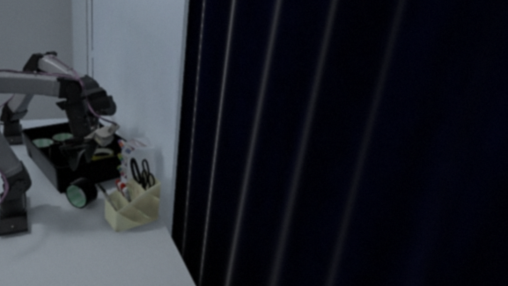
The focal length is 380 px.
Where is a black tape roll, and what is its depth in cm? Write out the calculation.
Location: (77, 197)
Edges: (67, 200), (95, 186)
Span in pixels = √((95 − 67)² + (200 − 186)²) = 31 px
Actual span ≈ 10.1 cm
Depth = focal length × actual span / span in pixels = 380 × 10.1 / 31 = 123.8 cm
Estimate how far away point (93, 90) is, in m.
1.17
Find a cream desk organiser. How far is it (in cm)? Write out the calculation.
Location: (135, 212)
Edges: (104, 211), (160, 194)
Span in pixels = √((160 − 104)² + (211 − 194)²) = 59 px
Actual span ≈ 17.6 cm
Depth = focal length × actual span / span in pixels = 380 × 17.6 / 59 = 113.4 cm
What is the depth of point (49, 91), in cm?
107.0
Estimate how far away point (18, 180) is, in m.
1.09
